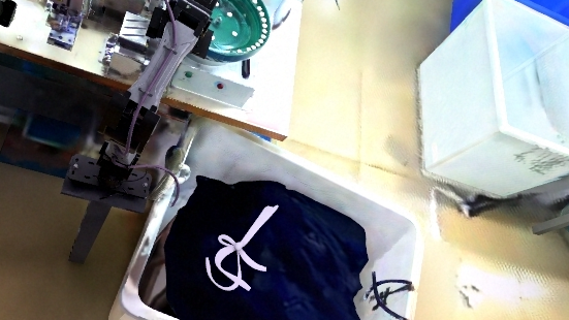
How far does the green bowl at (249, 25) sit from the button feeder mechanism at (131, 62) in feet? Use a full sentence.
=> The distance from the button feeder mechanism at (131, 62) to the green bowl at (249, 25) is 1.2 ft.
what is distance of the white bin at (499, 126) to the camera
Answer in feet. Use a full sentence.
=> In this image, the depth of the white bin at (499, 126) is roughly 7.9 ft.
Taking 2.6 ft as the threshold, is the green bowl at (249, 25) beyond it from the camera? Answer yes or no.
=> Yes.
I want to know how far the navy fabric at (260, 317) is from the camera. Answer in feet. Use a full sentence.
=> The camera is separated from the navy fabric at (260, 317) by 5.6 ft.
